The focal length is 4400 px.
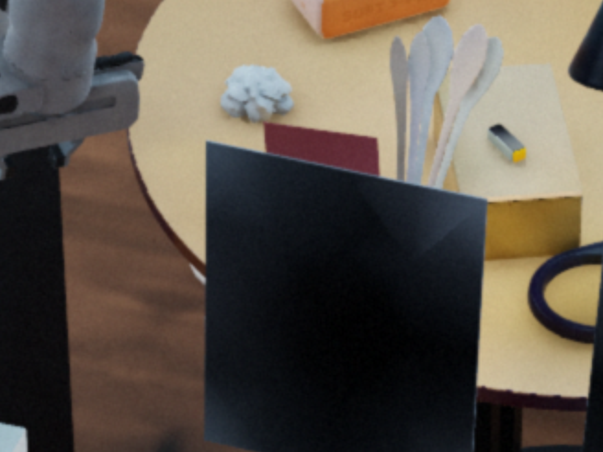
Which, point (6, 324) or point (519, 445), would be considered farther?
point (519, 445)

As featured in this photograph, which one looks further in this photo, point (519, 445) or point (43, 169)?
point (519, 445)

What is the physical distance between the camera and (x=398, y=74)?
4556mm

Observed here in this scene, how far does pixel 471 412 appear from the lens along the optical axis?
336.5cm

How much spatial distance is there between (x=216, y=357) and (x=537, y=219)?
1.248 m

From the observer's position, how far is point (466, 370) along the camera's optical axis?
10.960ft

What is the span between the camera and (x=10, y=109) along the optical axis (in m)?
4.158

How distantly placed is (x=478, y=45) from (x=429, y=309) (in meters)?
1.260

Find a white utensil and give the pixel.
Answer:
[475,50]

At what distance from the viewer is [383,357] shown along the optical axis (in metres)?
3.358

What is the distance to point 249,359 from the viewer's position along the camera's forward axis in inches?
133.94

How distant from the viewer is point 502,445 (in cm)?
541.1

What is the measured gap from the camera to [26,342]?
4952 millimetres

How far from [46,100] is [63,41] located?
80 millimetres

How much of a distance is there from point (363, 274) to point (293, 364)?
11.7 centimetres

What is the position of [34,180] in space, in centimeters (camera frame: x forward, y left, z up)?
(481.7, 29.3, 4.9)

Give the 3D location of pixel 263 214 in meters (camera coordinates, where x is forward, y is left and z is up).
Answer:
(3.307, 0.028, 0.009)

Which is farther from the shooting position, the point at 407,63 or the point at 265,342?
the point at 407,63
